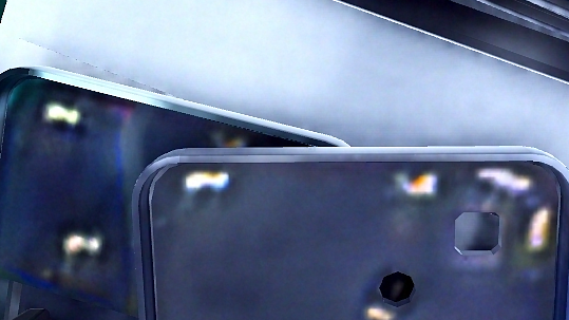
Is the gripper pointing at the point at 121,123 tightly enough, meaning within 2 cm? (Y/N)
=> N
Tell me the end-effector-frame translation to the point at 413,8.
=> right: 1.3 cm / up: 4.4 cm / forward: 4.3 cm
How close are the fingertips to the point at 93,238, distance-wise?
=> 5.8 cm
